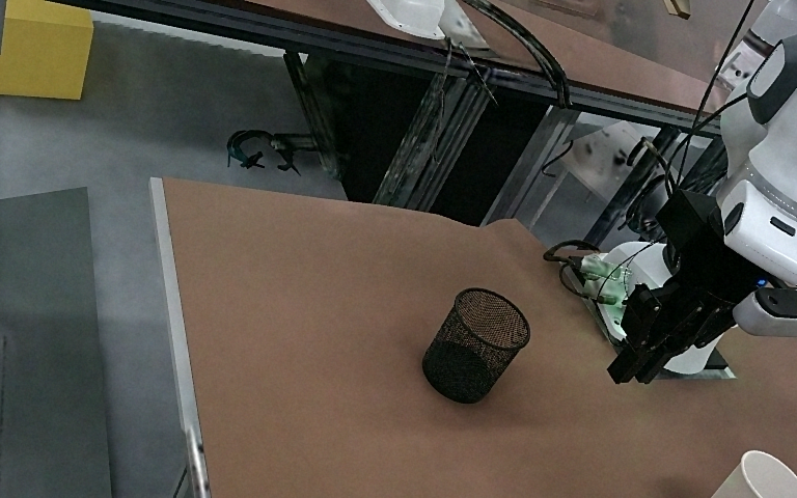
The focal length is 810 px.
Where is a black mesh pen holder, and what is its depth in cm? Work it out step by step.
Location: (457, 384)
Endpoints: (444, 322), (504, 370)
Apparent size = sqrt((504 - 444)**2 + (370 - 322)**2) = 77 px
True size ~ 8.1 cm
Depth = focal length * true size / apparent size = 810 * 8.1 / 77 = 85.2 cm
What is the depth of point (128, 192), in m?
2.080
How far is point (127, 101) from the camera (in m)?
2.383
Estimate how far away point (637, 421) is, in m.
0.979
